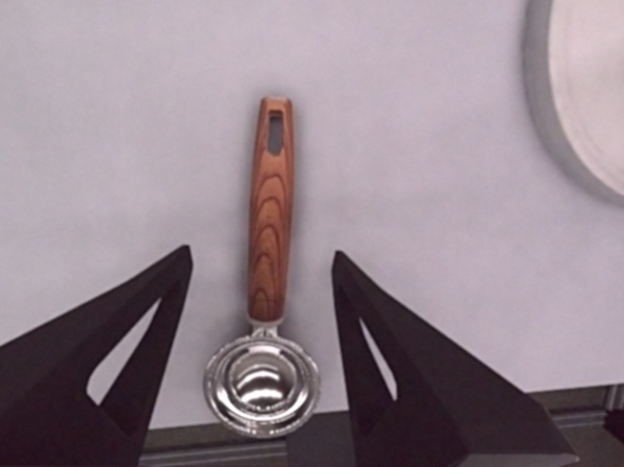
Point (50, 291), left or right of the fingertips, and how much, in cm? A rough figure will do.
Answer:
For point (50, 291): 13 cm to the left.
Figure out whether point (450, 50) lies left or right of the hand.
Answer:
Right, as far as I can tell.
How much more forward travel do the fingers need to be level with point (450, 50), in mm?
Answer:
Around 75 mm forward.
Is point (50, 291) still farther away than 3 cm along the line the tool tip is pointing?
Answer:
no
